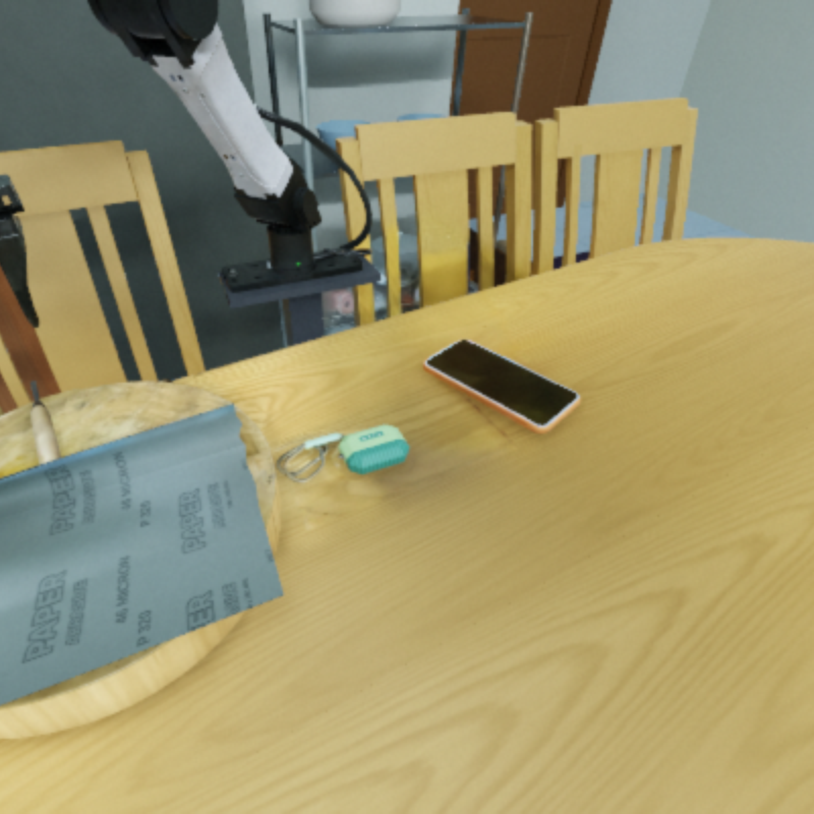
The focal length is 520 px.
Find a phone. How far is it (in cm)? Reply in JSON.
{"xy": [536, 399], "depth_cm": 55.3}
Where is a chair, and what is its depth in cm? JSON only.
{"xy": [662, 127], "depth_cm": 107.6}
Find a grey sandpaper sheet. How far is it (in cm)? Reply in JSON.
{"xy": [131, 513], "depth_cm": 39.2}
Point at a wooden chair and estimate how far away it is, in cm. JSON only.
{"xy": [70, 300], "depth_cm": 85.7}
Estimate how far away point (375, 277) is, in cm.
77.2
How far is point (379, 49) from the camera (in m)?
1.88
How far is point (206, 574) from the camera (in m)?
0.34
